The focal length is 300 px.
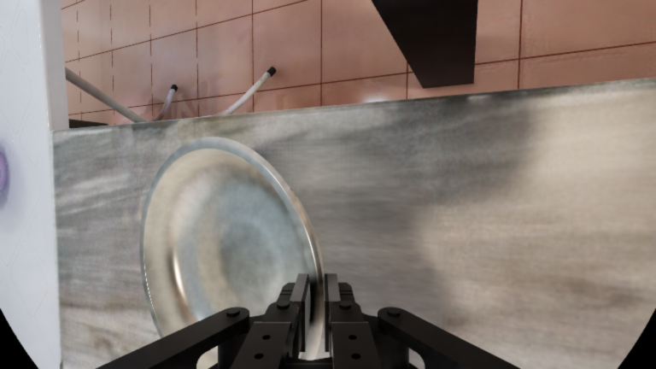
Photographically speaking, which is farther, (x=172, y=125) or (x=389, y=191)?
(x=172, y=125)

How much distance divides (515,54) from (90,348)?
109.7 centimetres

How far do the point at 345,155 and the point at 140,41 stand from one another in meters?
1.669

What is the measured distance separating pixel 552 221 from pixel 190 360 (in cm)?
20.7

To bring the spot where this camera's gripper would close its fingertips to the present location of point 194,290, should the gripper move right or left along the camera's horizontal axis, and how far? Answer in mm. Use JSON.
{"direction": "left", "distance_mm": 101}

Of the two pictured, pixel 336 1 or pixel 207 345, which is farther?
pixel 336 1

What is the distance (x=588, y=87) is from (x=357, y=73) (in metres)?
0.900

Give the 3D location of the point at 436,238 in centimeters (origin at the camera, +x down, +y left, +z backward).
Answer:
(3.9, -7.7, -21.7)

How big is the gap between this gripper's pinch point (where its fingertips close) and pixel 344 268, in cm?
9.4

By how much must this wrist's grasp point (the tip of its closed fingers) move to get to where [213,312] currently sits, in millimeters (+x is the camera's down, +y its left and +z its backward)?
(40, 83, -77)

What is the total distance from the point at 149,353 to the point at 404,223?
6.94 inches

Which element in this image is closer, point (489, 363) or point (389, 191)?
point (489, 363)

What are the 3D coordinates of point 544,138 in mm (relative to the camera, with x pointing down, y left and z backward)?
(-28, -133, -188)

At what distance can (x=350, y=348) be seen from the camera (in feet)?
0.277

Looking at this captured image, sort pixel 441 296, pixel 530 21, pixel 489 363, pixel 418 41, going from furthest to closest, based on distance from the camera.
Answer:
1. pixel 530 21
2. pixel 418 41
3. pixel 441 296
4. pixel 489 363

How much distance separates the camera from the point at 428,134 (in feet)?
0.709

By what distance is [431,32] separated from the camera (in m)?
0.541

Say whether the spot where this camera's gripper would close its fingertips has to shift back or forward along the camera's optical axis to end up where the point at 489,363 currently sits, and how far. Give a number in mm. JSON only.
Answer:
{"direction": "back", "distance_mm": 72}

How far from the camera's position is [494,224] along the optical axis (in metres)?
0.201

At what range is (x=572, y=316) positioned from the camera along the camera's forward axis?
0.611 feet

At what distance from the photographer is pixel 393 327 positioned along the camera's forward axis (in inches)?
4.18

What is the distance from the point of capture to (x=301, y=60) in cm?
110.5

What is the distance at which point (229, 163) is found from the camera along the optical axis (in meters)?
0.209

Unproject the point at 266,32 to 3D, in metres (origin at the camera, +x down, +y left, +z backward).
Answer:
(-0.582, 0.233, -1.162)

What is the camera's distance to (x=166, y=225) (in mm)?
240

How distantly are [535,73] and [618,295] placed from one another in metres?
0.827

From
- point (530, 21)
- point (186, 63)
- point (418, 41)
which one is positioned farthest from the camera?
point (186, 63)
